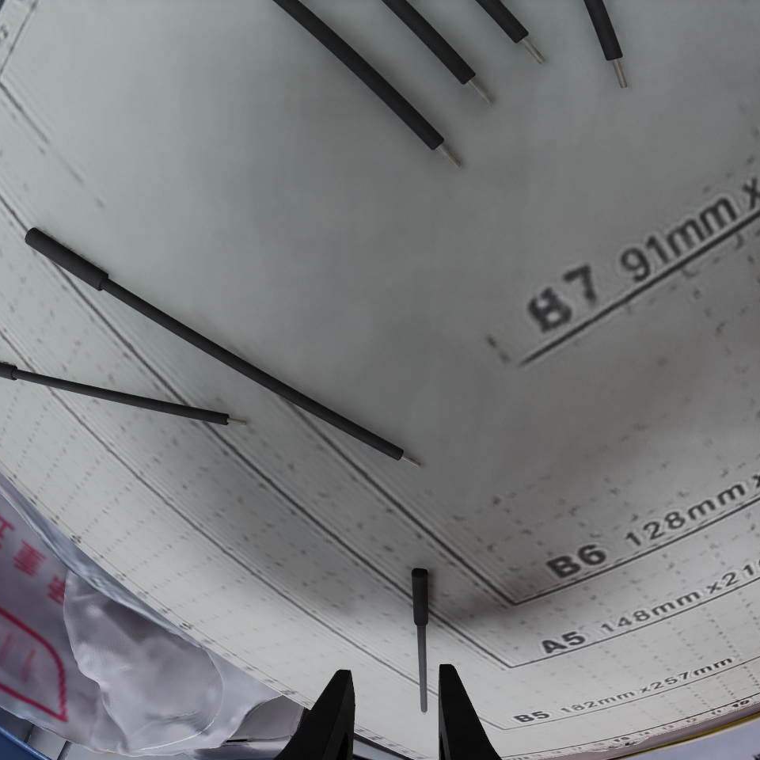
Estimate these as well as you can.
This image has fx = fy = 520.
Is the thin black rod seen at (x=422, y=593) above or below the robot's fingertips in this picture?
Above.
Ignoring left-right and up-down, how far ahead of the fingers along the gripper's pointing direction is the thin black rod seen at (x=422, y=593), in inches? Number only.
0.4
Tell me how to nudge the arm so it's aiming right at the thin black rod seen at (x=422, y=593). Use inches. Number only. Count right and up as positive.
0.3, 0.8
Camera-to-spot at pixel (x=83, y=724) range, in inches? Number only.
7.1
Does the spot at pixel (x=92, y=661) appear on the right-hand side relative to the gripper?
No.
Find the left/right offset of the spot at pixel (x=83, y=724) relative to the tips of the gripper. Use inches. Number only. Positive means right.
-6.5
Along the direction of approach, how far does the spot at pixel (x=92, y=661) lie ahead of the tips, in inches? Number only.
2.1
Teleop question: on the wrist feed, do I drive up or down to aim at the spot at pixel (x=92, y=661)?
down
